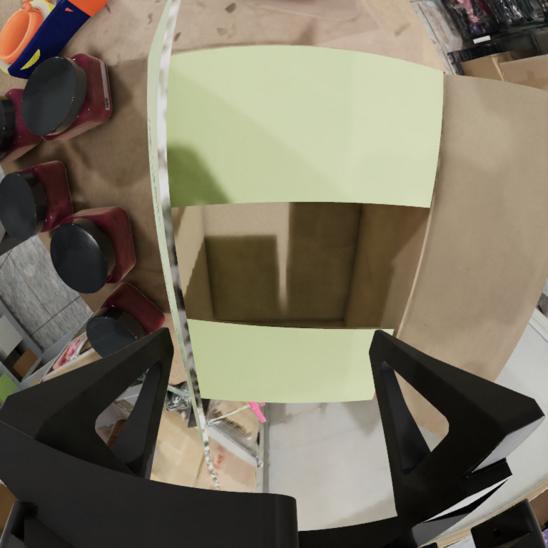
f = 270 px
Please report the distance between the lens and the red jar at [57, 175]. Roughly is fine. Tell me briefly.
Answer: Looks like 24 cm.
Does pixel [82, 308] appear deeper in the image than pixel [251, 295]? Reply YES or NO.
Answer: YES
Estimate depth: pixel [233, 18]. Roughly is fine. Answer in a sentence.
Answer: It's 19 cm away.
What's the z-distance of pixel [110, 200] from the camera? Roughly is fine. Answer in a sentence.
Answer: Its depth is about 28 cm.
Order pixel [541, 220] and pixel [252, 393] by distance to the camera: which is closest? Tell me briefly.
Answer: Pixel [541, 220], it seems.
